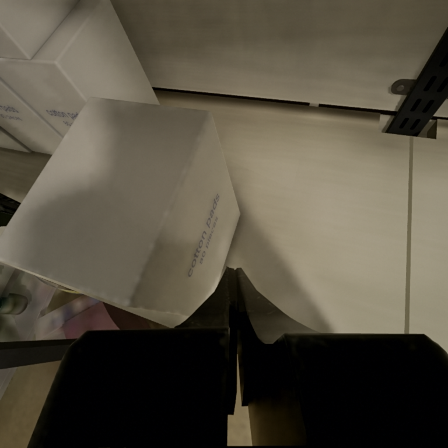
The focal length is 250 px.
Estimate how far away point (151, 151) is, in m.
0.141
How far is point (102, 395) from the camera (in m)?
0.028
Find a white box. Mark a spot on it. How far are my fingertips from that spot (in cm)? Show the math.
Where the fingertips would meet: at (232, 266), depth ≈ 14.1 cm
White box: at (167, 244), depth ≈ 13.2 cm
Ahead = object depth - fingertip depth = 13.2 - 14.1 = -0.9 cm
Right of the fingertips ≈ -3.5 cm
Down from the fingertips ≈ -1.3 cm
Total distance = √(ahead² + right² + down²) = √((-0.9)² + (-3.5)² + (-1.3)²) = 3.8 cm
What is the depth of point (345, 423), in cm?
2.6
